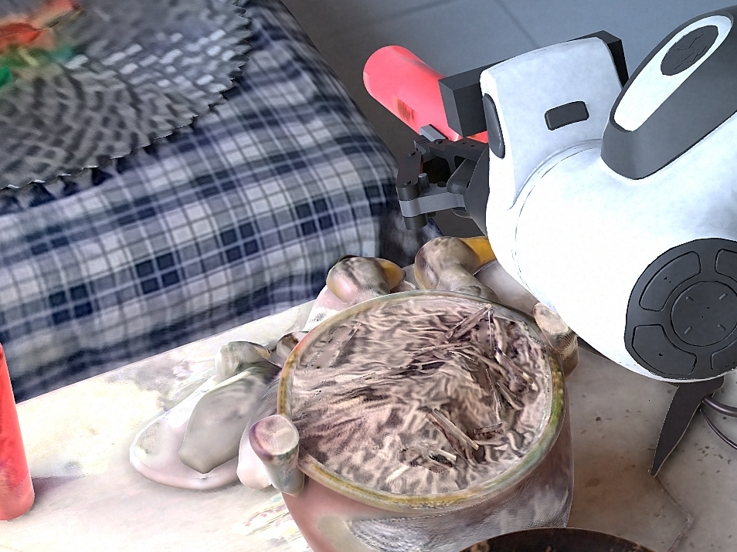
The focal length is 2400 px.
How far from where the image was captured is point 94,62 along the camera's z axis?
231.8 cm

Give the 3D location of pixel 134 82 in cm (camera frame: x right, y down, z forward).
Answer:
(-22.3, -18.4, 228.1)

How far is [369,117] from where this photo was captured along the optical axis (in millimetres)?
2607

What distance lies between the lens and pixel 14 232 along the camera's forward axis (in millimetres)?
2120

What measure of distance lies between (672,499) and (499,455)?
0.645ft

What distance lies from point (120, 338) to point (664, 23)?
2.859ft

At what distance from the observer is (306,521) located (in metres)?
1.408

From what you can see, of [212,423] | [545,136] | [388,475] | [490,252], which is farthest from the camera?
[490,252]

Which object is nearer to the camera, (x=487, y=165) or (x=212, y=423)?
(x=487, y=165)

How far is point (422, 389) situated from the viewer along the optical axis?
4.575 feet

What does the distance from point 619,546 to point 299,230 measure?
33.71 inches

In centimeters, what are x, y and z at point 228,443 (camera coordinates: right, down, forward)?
(-9.1, 10.9, 155.3)

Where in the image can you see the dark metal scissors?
(692, 391)

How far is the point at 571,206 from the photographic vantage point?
1.107m

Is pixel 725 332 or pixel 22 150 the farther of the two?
pixel 22 150

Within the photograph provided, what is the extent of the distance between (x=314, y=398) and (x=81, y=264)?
72.4 centimetres

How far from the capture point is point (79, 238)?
2.113 m

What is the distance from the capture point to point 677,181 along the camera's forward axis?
1.064m
